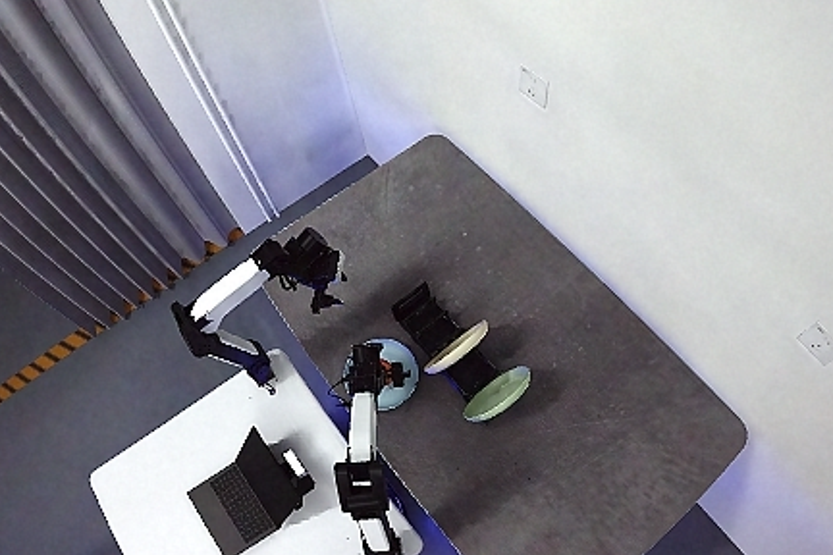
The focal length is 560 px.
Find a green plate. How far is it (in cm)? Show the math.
Pixel: (490, 405)
Opposite edges: (469, 419), (529, 370)
Size in pixels = √((529 - 469)² + (419 - 370)²) = 77 px
True size ≈ 18.9 cm
Distance = focal length · true size / size in pixels = 560 · 18.9 / 77 = 137.5 cm
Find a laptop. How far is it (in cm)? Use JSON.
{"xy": [236, 515], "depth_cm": 125.7}
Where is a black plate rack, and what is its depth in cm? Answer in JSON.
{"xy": [429, 324], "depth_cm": 142.1}
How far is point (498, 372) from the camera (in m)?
1.32
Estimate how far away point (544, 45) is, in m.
1.13
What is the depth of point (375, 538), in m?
1.01
